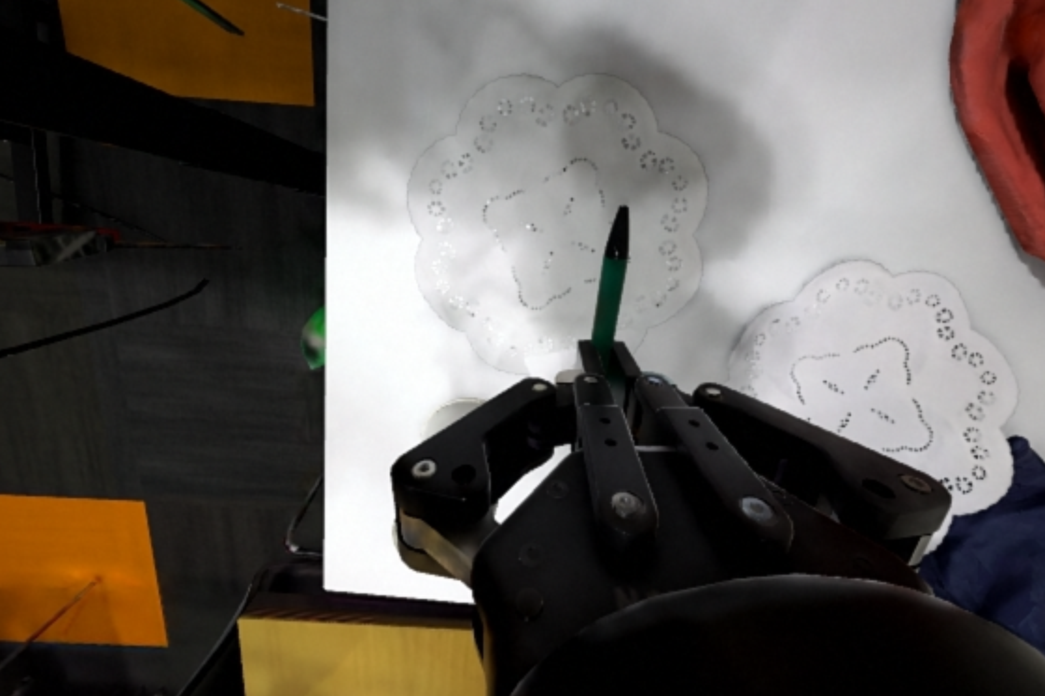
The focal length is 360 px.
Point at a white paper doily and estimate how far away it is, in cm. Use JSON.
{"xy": [512, 168], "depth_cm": 28.6}
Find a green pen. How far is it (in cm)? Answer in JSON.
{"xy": [616, 258], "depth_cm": 13.6}
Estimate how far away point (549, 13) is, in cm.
26.6
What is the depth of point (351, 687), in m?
0.389
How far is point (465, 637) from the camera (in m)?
0.377
